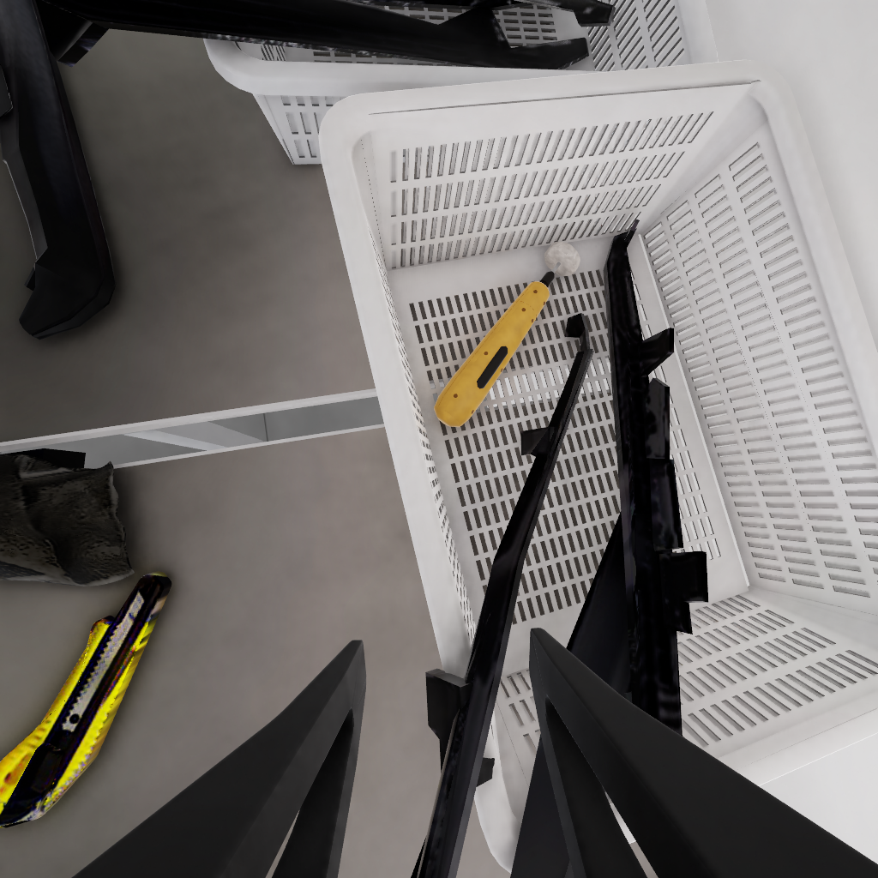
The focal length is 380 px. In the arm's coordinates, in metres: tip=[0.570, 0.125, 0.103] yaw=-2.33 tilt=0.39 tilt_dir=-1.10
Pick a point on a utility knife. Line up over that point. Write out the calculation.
Utility knife: at (91, 685)
Going straight down, the gripper lands at: (408, 543)
Error right in the image ≈ -0.201 m
Error up in the image ≈ -0.073 m
Image right, in the arm's axes = (cos(yaw), sin(yaw)) = (cos(-2.33), sin(-2.33)) = (-0.688, -0.725)
Image up, in the arm's axes = (-sin(yaw), cos(yaw)) = (0.725, -0.688)
Move = error right × image right + error up × image up = -0.201 × (-0.688, -0.725) + (-0.073) × (0.725, -0.688) = (0.085, 0.196) m
Target = tip + move = (0.570, 0.125) + (0.085, 0.196) = (0.655, 0.321) m
Length of the move = √(0.085² + 0.196²) = 0.214 m
Already lined up (within 0.02 m)? 0.214 ≥ 0.02, so no
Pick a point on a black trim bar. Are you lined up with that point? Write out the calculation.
Black trim bar: at (683, 575)
Going straight down, the gripper lands at: (408, 543)
Error right in the image ≈ 0.138 m
Error up in the image ≈ -0.007 m
Image right, in the arm's axes = (cos(yaw), sin(yaw)) = (cos(-2.33), sin(-2.33)) = (-0.688, -0.725)
Image up, in the arm's axes = (-sin(yaw), cos(yaw)) = (0.725, -0.688)
Move = error right × image right + error up × image up = 0.138 × (-0.688, -0.725) + (-0.007) × (0.725, -0.688) = (-0.100, -0.095) m
Target = tip + move = (0.570, 0.125) + (-0.100, -0.095) = (0.470, 0.030) m
Length of the move = √((-0.100)² + (-0.095)²) = 0.138 m
Lined up (within 0.02 m)? 0.138 ≥ 0.02, so no
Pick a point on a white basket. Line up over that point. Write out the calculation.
White basket: at (808, 552)
Going straight down, the gripper lands at: (408, 543)
Error right in the image ≈ 0.285 m
Error up in the image ≈ -0.015 m
Image right, in the arm's axes = (cos(yaw), sin(yaw)) = (cos(-2.33), sin(-2.33)) = (-0.688, -0.725)
Image up, in the arm's axes = (-sin(yaw), cos(yaw)) = (0.725, -0.688)
Move = error right × image right + error up × image up = 0.285 × (-0.688, -0.725) + (-0.015) × (0.725, -0.688) = (-0.207, -0.196) m
Target = tip + move = (0.570, 0.125) + (-0.207, -0.196) = (0.363, -0.071) m
Length of the move = √((-0.207)² + (-0.196)²) = 0.285 m
Already lined up (within 0.02 m)? 0.285 ≥ 0.02, so no
